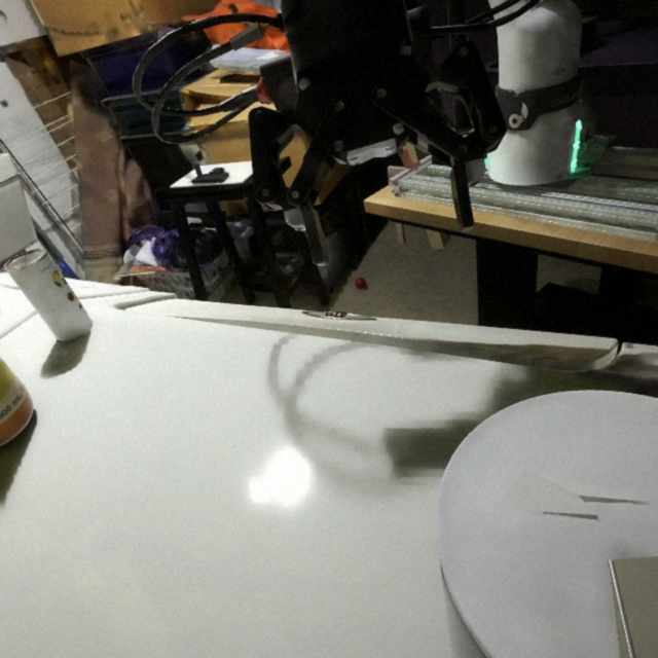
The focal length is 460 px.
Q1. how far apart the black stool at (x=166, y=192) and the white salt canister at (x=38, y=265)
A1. 1.320 m

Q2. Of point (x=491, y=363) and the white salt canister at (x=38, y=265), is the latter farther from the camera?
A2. yes

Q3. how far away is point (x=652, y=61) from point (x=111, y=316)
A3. 0.928 m

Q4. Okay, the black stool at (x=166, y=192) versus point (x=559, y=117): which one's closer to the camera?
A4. point (x=559, y=117)

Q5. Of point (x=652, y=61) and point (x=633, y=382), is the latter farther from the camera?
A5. no

